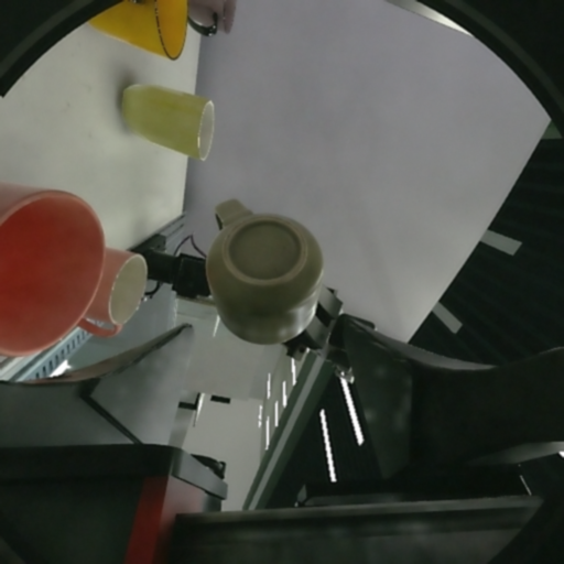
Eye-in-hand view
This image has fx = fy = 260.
Q1. How wide should I open the fingers to get around the small olive brown cup located at <260, 308>?
A1. The small olive brown cup located at <260, 308>: about 5.7 centimeters.

Q2. For the log: distance between the small olive brown cup located at <260, 308> and the light green cup located at <186, 132>?
A2. I get 35.7 centimeters.

